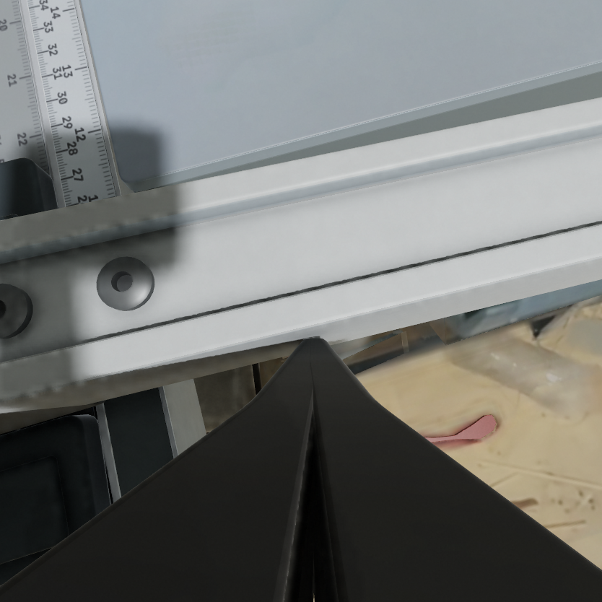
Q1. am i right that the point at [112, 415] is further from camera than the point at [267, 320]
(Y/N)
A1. Y.

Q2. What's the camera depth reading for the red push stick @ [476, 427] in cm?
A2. 94 cm.

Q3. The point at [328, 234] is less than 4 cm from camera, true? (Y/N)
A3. N.

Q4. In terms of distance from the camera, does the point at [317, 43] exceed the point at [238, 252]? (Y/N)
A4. Y.

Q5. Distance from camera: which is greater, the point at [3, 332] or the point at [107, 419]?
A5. The point at [107, 419].

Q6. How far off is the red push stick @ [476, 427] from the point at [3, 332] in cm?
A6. 102 cm.

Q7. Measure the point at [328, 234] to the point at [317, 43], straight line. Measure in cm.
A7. 11 cm.

